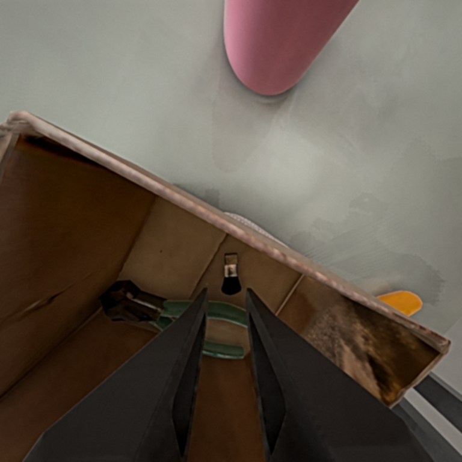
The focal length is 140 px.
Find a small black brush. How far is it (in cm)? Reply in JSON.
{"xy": [231, 274], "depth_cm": 13.0}
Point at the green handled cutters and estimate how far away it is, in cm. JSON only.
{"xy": [133, 298], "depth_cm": 10.9}
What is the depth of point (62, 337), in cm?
9.2
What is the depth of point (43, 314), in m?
0.067
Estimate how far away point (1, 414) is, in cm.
6.7
